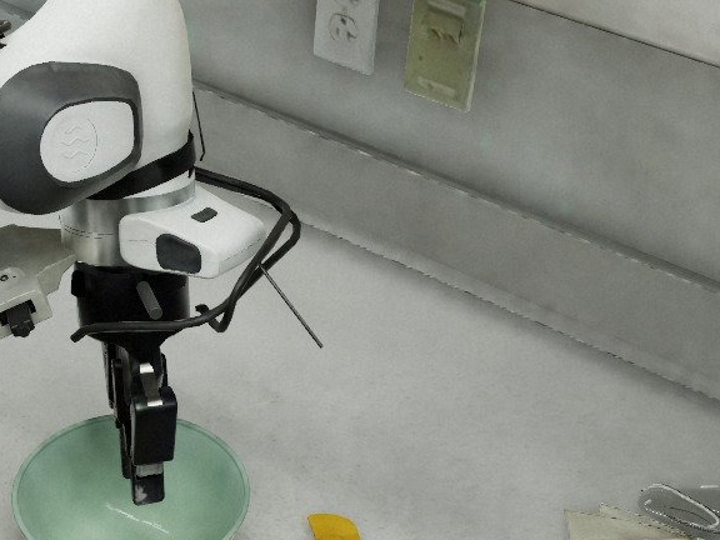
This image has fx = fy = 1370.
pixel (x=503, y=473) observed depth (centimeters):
115
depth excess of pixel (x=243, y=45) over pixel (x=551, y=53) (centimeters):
19
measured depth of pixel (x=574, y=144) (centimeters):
126
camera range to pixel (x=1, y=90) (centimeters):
74
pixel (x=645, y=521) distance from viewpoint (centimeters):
112
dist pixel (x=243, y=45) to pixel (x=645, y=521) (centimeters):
64
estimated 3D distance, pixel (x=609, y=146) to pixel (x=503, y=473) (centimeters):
32
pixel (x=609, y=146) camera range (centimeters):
124
